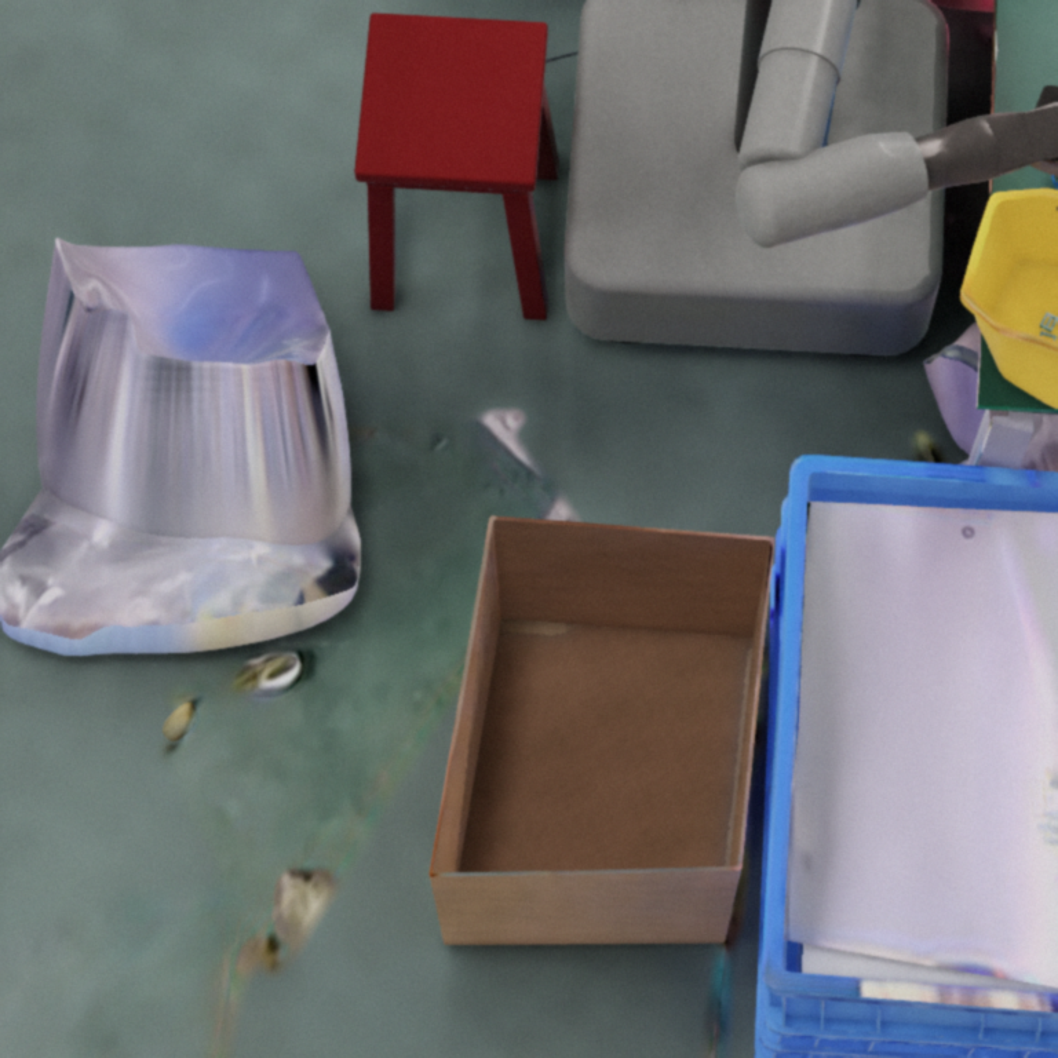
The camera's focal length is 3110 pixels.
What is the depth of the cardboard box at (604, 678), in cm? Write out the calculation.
Real size ≈ 57.8 cm
Opposite edges: (578, 943), (620, 525)
Size in the image = √((620 − 578)² + (943 − 525)²) = 420 px
Distance from the camera = focal length × real size / size in the image = 3110 × 57.8 / 420 = 428.0 cm
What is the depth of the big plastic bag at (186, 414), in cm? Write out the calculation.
Real size ≈ 56.1 cm
Opposite edges: (176, 652), (194, 245)
Size in the image = √((194 − 176)² + (652 − 245)²) = 407 px
Distance from the camera = focal length × real size / size in the image = 3110 × 56.1 / 407 = 428.7 cm
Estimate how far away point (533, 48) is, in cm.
415.0
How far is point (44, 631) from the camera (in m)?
4.289
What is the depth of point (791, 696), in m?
3.756
